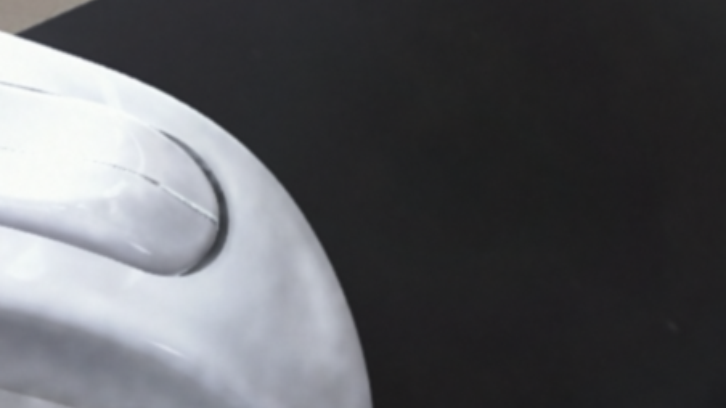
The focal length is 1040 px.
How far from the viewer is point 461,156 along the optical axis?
296mm

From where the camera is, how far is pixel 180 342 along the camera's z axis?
9.6 centimetres

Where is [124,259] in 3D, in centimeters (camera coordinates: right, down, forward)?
(-2.3, 0.5, 9.7)

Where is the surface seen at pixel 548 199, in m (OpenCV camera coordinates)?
(0.050, -0.001, 0.282)

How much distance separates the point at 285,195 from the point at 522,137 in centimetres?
18.8

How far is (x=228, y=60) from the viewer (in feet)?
1.102

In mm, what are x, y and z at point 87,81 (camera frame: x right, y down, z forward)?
(-29, -13, 107)

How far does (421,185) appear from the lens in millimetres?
291

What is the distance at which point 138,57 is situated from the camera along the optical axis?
34.3 cm

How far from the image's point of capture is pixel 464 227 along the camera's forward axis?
27.9cm

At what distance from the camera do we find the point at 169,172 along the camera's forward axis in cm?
10.3

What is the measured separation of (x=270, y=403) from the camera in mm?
105

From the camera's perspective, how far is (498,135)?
0.984 ft
